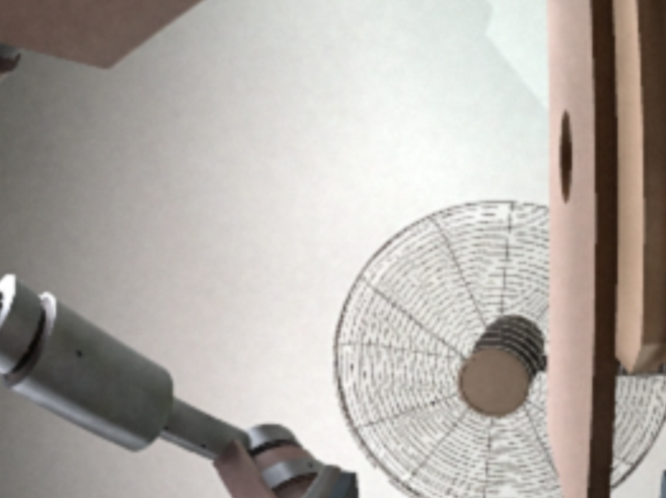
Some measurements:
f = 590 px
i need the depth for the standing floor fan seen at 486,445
110 centimetres
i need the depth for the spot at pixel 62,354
29 centimetres
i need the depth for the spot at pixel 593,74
10 centimetres
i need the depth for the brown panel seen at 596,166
10 centimetres
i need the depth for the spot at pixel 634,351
9 centimetres
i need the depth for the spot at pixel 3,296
29 centimetres
